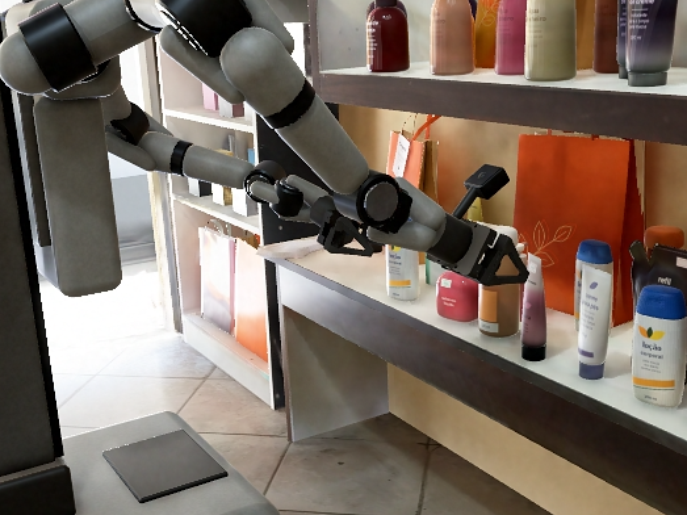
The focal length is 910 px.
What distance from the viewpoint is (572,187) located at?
1.390 m

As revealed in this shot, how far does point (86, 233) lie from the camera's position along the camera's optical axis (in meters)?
1.280

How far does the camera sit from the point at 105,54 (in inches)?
45.46

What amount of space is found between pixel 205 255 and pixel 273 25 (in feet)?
5.400

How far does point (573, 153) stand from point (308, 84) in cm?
55.6

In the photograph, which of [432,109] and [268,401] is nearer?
[432,109]

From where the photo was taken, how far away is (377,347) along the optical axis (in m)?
1.612

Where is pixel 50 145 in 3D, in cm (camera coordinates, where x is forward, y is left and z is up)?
(123.3, 39.8, 15.2)

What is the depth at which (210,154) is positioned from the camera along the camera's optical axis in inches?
64.20

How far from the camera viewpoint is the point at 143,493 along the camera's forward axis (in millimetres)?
1411

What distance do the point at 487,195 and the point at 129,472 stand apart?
76.1 cm

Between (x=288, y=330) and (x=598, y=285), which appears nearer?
(x=598, y=285)

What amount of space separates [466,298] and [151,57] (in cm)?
150.6

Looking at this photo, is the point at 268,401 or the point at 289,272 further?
the point at 268,401

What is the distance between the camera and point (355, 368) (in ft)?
6.802

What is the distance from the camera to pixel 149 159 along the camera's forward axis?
5.360 feet

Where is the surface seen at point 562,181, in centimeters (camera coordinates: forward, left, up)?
(140.4, -33.6, 11.6)
